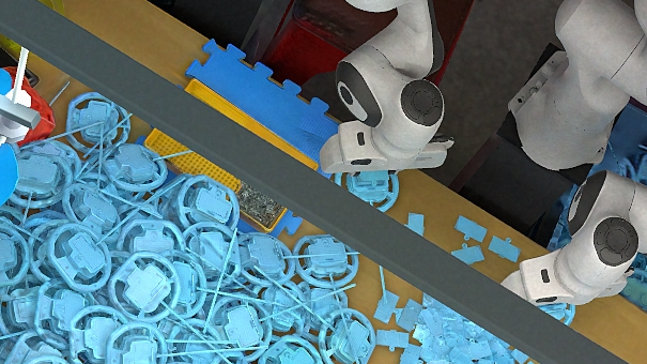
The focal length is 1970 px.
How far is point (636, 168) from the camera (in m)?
4.090
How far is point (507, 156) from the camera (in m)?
3.373
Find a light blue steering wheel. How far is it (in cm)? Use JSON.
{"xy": [338, 266], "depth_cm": 315.3}
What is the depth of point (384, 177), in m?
3.193
